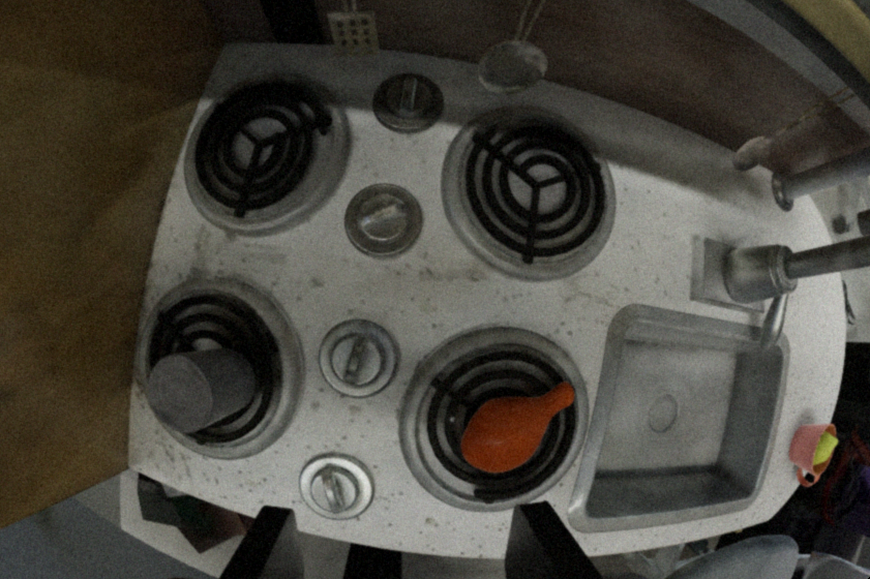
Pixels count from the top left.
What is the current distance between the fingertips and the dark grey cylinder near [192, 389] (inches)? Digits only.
5.7
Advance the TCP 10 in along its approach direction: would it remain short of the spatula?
no
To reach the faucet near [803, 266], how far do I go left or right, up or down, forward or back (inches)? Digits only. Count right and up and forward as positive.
(10.9, 2.5, 3.5)
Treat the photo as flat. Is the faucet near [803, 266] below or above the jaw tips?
above
